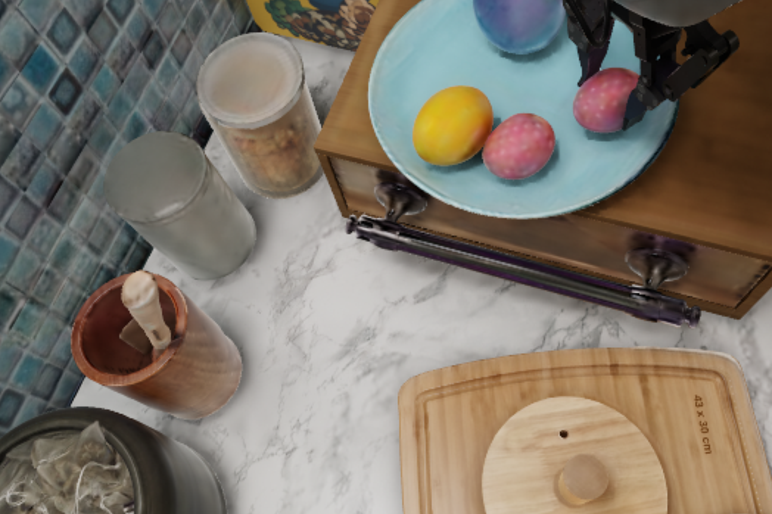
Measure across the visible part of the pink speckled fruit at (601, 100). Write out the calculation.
Physical size ≈ 5.3 cm
Edge pixels: (592, 130), (613, 67)
Size in the image = √((613 − 592)² + (130 − 67)²) = 66 px
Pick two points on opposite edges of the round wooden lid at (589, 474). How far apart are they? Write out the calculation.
Physical size ≈ 14.1 cm
Edge pixels: (482, 474), (662, 474)
Size in the image = 662 − 482 = 180 px
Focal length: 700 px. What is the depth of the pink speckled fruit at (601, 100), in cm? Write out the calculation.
Depth = focal length × physical size / size in the image = 700 × 5.3 / 66 = 56.2 cm
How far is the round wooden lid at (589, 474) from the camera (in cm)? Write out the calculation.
Depth = focal length × physical size / size in the image = 700 × 14.1 / 180 = 54.8 cm
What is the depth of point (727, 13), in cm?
63.0
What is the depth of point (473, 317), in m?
0.67
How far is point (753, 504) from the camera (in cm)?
55.9
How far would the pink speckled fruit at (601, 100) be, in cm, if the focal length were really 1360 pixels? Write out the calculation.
Depth = focal length × physical size / size in the image = 1360 × 5.3 / 66 = 109.2 cm
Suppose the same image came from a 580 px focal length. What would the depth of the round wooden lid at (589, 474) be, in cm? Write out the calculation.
Depth = focal length × physical size / size in the image = 580 × 14.1 / 180 = 45.4 cm
